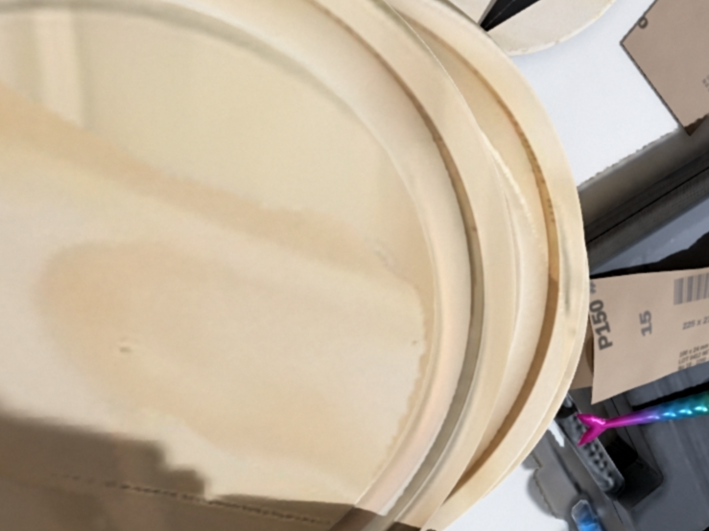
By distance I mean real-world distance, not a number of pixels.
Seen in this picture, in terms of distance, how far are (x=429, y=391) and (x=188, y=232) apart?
0.079 metres

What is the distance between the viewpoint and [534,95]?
0.492ft

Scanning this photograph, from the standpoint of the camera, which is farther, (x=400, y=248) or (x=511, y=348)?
(x=511, y=348)

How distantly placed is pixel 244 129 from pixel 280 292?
4.1 cm

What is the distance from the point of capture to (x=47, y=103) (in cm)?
12.0

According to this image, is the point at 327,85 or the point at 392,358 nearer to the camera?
the point at 327,85

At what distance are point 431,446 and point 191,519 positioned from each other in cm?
6.6

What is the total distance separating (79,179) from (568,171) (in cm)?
13.2

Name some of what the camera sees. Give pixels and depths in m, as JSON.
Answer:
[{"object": "small brown sandpaper sheet", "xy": [668, 46], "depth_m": 0.302}]

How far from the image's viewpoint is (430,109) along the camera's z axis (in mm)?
128

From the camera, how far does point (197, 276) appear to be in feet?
0.439

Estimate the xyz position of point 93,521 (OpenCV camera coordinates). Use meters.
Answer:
(-0.062, 0.062, 0.148)

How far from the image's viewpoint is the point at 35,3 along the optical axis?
0.114 metres

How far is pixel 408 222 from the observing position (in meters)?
0.136

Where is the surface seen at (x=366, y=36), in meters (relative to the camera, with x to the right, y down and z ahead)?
(0.003, -0.055, 0.122)

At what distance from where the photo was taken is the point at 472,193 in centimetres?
13.6

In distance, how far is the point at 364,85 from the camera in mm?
129

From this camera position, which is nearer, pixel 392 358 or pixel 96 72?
pixel 96 72
